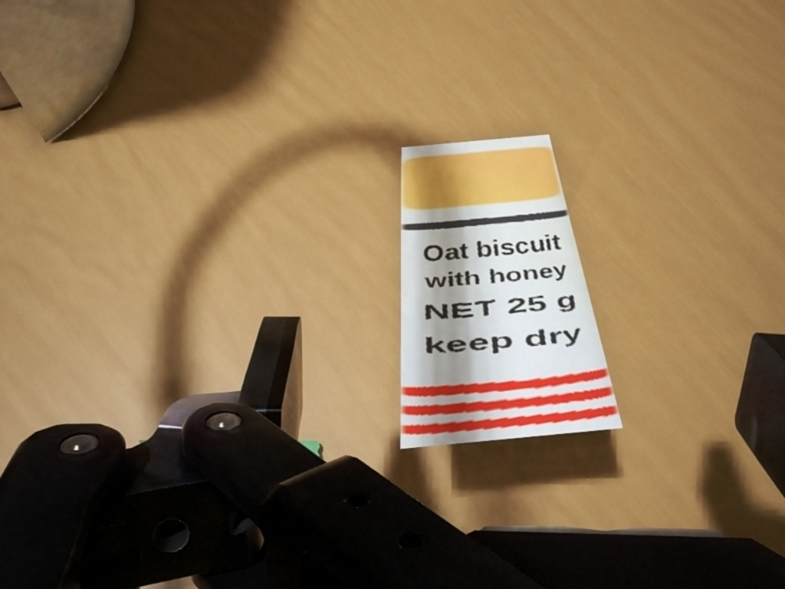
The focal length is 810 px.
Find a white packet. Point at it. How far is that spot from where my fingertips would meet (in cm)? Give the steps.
Where the fingertips would meet: at (513, 342), depth ≈ 17.3 cm
White packet: at (493, 264), depth ≈ 21.7 cm
Forward = object depth − fingertip depth = 21.7 − 17.3 = 4.4 cm
Right of the fingertips ≈ 0.1 cm
Down from the fingertips ≈ -1.8 cm
Distance = √(forward² + right² + down²) = √(4.4² + 0.1² + (-1.8)²) = 4.8 cm
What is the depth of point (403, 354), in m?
0.202
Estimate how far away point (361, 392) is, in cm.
26.3
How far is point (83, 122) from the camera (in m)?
0.295
